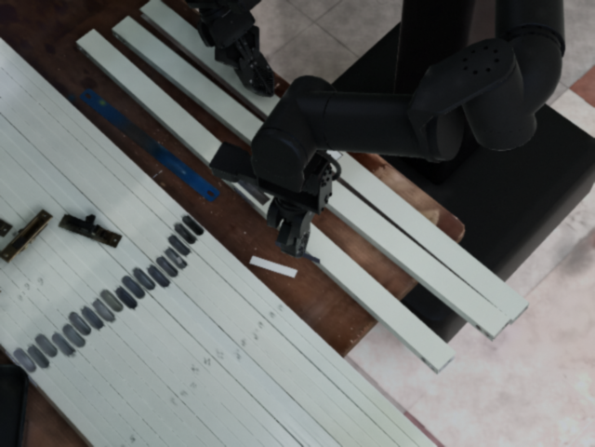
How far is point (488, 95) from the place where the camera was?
137.9 cm

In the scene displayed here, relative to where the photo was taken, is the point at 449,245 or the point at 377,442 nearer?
the point at 377,442

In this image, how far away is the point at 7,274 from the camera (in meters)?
1.854

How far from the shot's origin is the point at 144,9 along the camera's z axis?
83.39 inches

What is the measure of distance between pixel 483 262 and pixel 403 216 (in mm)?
642

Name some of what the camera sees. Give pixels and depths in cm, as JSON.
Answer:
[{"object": "white metal profile", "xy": [384, 234], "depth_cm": 190.0}, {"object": "brown latch", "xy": [29, 231], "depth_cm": 188.0}, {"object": "long white aluminium profile", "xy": [234, 297], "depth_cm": 182.9}]

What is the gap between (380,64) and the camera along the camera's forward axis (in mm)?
2750

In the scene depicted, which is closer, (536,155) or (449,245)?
(449,245)

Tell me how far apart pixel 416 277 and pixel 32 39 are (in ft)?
2.626

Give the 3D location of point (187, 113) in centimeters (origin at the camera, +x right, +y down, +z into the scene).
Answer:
(-18.3, -18.3, 201.4)

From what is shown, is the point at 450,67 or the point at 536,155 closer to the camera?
the point at 450,67

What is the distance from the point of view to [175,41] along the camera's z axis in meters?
2.107

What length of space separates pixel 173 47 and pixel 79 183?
1.072 feet

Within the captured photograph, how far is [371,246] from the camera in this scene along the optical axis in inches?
75.27

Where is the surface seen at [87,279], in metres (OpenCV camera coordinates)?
(-0.319, 0.086, 1.847)

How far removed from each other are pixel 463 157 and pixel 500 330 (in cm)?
81.9

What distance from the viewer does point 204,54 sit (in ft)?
6.792

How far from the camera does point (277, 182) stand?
5.093ft
